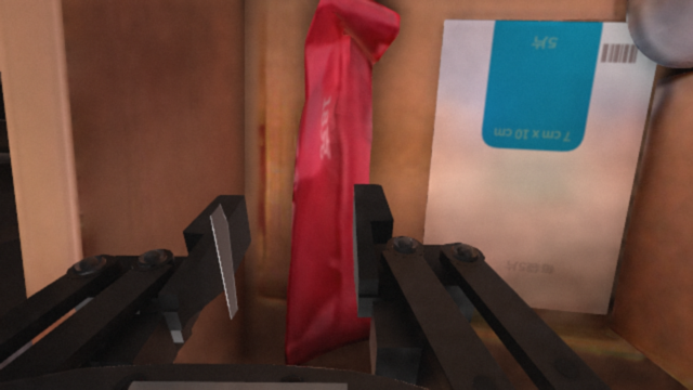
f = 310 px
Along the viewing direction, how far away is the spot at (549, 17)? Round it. Approximately 15 cm.
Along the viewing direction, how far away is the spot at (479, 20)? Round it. Approximately 15 cm.
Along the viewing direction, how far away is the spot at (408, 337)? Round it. Approximately 4 cm.
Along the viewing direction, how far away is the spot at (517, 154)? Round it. Approximately 16 cm.
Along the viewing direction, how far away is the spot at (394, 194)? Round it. Approximately 17 cm.
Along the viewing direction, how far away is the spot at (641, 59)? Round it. Approximately 15 cm.
